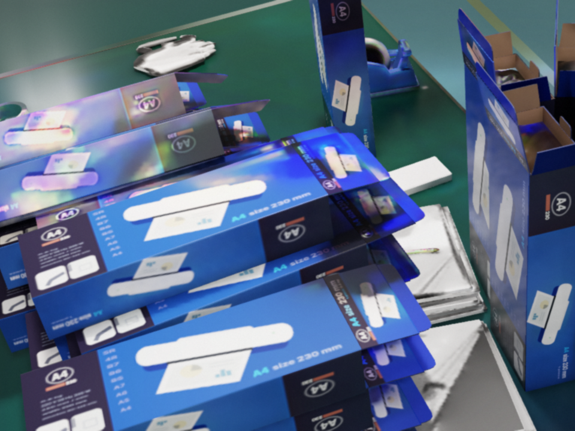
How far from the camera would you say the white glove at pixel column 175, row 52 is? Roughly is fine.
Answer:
about 2.1 m
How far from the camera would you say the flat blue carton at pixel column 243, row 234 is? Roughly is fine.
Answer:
about 1.1 m
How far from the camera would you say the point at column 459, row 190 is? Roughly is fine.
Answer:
about 1.6 m
